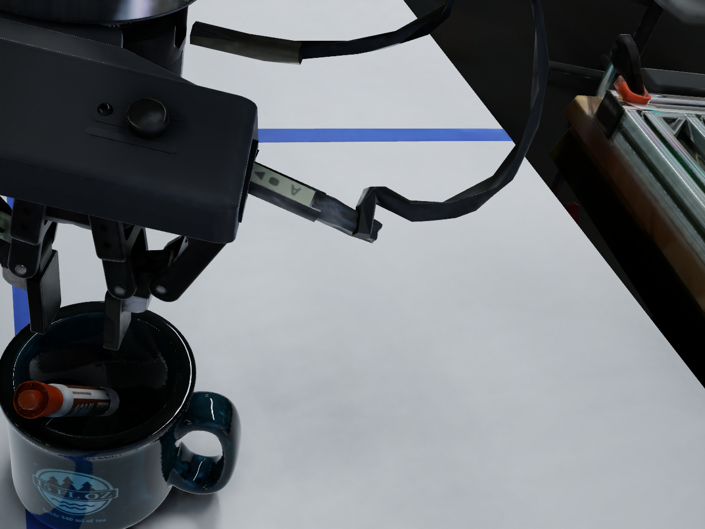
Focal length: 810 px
Comparing the spot at pixel (410,513) with the marker near (74,406), the nearer to the camera is the marker near (74,406).
The depth of the spot at pixel (583,345) exceeds that of the spot at pixel (76,105) by 46 cm.
The photo places the spot at pixel (94,397) at a depth of 46 cm.
The camera depth at the spot at pixel (451,261) is 72 cm.
The distance between the lens and the spot at pixel (121,122) is 21 cm.
